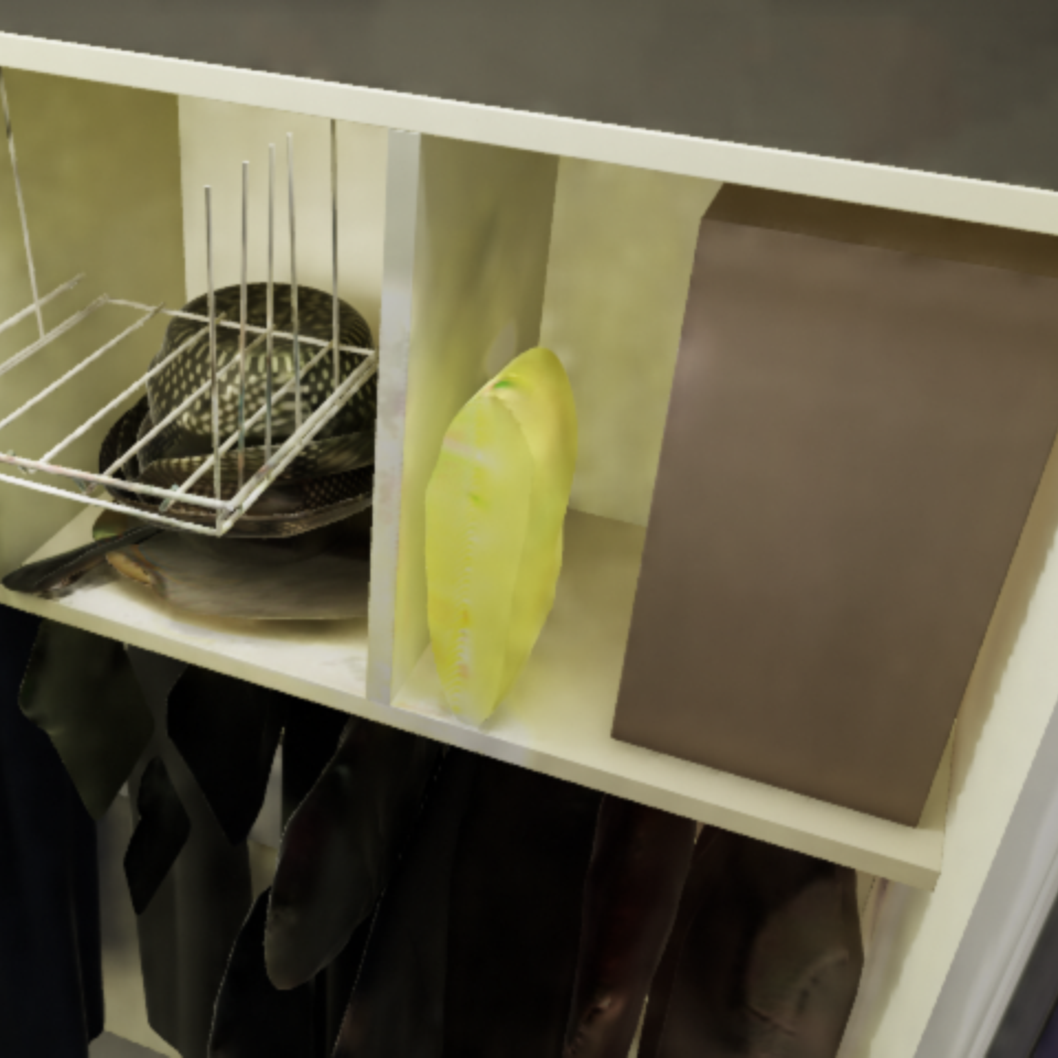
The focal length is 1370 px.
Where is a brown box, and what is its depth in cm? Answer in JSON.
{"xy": [880, 327], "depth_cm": 72.0}
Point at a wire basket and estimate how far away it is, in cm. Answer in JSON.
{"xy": [27, 470], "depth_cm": 81.0}
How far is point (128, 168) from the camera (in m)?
1.088
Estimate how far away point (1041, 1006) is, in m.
0.489
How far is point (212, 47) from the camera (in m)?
0.416
